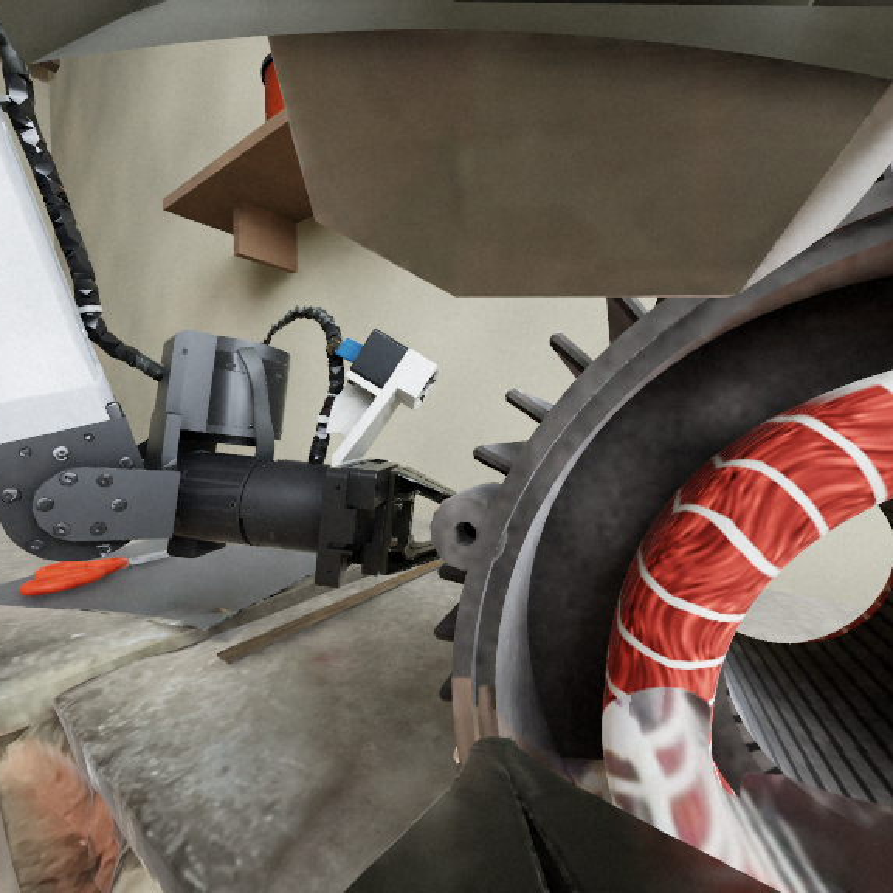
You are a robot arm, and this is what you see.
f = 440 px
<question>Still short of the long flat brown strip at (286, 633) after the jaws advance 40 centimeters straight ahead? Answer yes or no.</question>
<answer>No.</answer>
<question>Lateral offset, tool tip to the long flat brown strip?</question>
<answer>Left: 15.9 centimeters.</answer>
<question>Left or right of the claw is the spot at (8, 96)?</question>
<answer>Left.</answer>
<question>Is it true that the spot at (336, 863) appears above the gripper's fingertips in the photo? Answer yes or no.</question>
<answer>No.</answer>
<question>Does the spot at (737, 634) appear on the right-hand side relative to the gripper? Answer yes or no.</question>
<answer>Yes.</answer>
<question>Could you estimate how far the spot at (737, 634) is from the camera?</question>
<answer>Around 22.0 centimeters.</answer>
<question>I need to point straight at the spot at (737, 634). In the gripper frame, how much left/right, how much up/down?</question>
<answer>Right: 13.7 centimeters; down: 2.2 centimeters.</answer>
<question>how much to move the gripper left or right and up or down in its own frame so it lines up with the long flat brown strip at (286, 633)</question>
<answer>Left: 15.9 centimeters; down: 8.8 centimeters.</answer>
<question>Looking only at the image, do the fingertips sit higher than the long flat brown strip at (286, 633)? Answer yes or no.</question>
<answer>No.</answer>
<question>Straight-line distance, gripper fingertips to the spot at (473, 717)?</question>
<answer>Around 2.2 centimeters.</answer>
